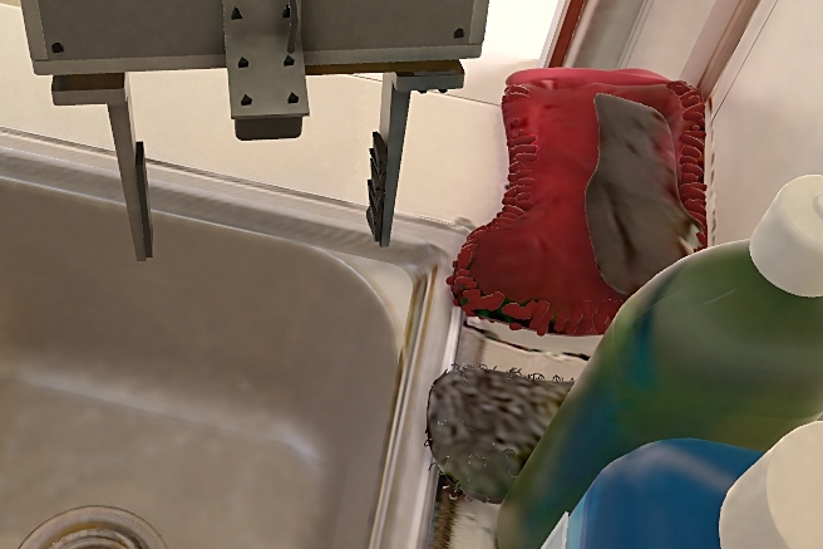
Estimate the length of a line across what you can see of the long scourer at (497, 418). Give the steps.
Physical span: about 7.1 cm
Edges: (483, 502), (505, 372)
Span in the image = sqrt((505 - 483)^2 + (502 - 372)^2) = 132 px
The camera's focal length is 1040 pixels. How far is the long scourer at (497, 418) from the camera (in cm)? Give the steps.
Distance = focal length * physical span / span in the image = 1040 * 7.1 / 132 = 55.9 cm
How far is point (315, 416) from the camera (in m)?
0.735
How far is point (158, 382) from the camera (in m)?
0.752
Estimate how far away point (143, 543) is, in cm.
70.4
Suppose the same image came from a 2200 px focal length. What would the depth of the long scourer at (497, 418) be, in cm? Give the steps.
Distance = focal length * physical span / span in the image = 2200 * 7.1 / 132 = 118.3 cm
